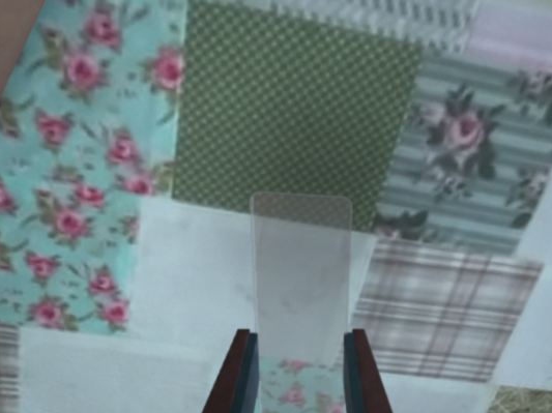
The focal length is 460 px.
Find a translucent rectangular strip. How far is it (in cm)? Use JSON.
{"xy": [297, 336], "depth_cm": 16.0}
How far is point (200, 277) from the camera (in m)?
0.219
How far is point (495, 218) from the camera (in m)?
0.212
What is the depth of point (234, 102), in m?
0.183
